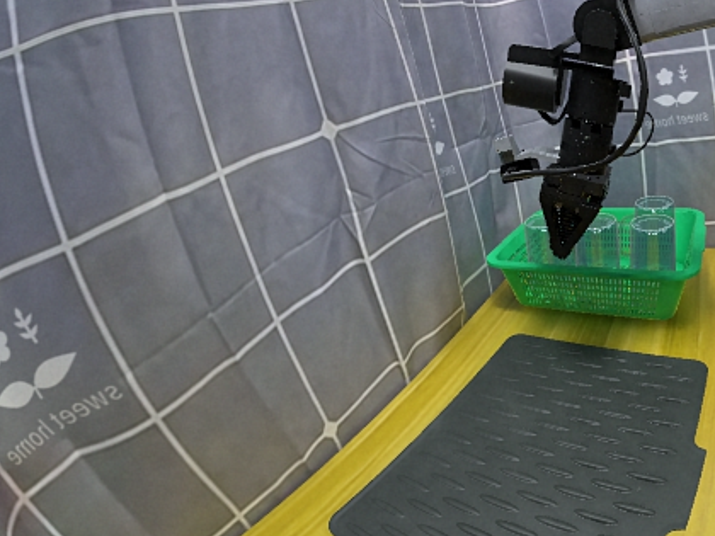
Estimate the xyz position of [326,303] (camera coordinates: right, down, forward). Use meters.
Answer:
(-0.036, 0.042, 0.495)

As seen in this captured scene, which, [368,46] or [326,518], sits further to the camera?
[368,46]

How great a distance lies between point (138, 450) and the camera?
33.3 centimetres

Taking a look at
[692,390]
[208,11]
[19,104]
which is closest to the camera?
[19,104]

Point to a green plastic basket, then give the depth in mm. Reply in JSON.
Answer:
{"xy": [671, 283], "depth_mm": 469}

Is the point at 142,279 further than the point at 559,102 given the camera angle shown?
No

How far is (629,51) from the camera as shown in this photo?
0.58 meters

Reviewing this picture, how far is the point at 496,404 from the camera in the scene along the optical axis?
500 mm

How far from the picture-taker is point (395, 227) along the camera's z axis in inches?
21.71

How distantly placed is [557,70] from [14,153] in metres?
0.51

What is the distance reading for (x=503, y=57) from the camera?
0.73 m

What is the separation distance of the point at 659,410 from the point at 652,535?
6.52 inches

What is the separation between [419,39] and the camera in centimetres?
62.2

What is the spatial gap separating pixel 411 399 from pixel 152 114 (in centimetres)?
46.4

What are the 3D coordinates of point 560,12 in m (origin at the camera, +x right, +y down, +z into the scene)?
(0.383, -0.475, 0.639)

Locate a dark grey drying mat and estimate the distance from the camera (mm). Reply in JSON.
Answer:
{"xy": [482, 528], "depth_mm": 346}

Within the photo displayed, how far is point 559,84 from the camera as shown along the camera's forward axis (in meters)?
0.38

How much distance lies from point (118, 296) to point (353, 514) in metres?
0.31

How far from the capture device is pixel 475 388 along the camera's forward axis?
53.9 centimetres
